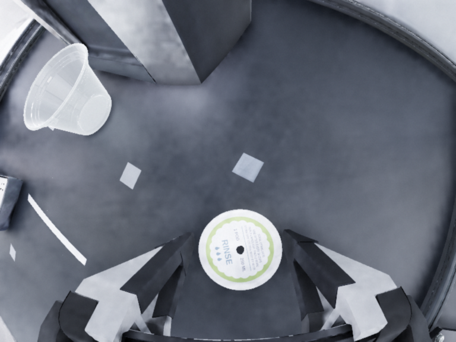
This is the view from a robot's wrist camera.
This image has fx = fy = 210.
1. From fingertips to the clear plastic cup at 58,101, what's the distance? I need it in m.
0.246 m
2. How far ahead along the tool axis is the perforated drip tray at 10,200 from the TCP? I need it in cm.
5.8 cm
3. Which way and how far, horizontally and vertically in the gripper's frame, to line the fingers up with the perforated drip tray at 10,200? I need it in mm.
322 mm to the left, 16 mm down
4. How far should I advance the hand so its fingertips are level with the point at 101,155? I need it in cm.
8.6 cm
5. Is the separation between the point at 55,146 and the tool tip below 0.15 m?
Nope
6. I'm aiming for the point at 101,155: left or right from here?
Left
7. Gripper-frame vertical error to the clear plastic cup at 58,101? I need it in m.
0.101 m up
